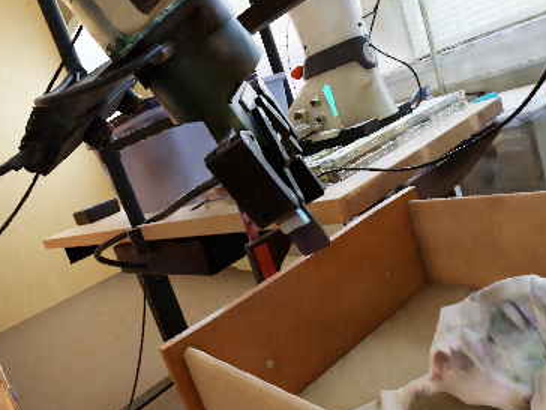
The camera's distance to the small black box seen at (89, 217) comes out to 53.5 inches.
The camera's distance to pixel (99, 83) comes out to 8.1 inches.
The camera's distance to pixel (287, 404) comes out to 10.2 inches.
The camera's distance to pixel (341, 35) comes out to 30.3 inches.
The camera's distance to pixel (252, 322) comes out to 16.2 inches.
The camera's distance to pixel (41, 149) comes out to 9.2 inches.
